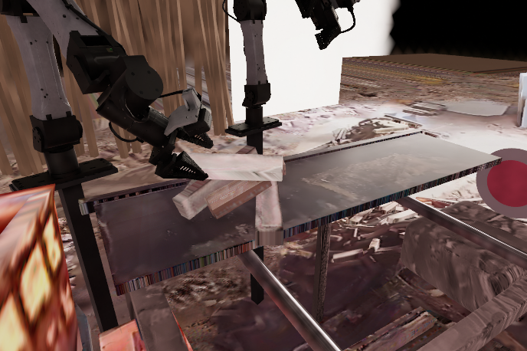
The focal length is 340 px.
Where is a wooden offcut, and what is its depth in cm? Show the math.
Pixel: (221, 165)
Edge pixels: (234, 180), (235, 154)
Size in pixels = √((235 - 234)² + (180 - 154)²) = 26 px
True size ≈ 5.3 cm
Distance = focal length · true size / size in pixels = 340 · 5.3 / 26 = 69.3 cm
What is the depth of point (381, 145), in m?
1.077
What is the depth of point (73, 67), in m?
0.536
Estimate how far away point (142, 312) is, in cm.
50.7
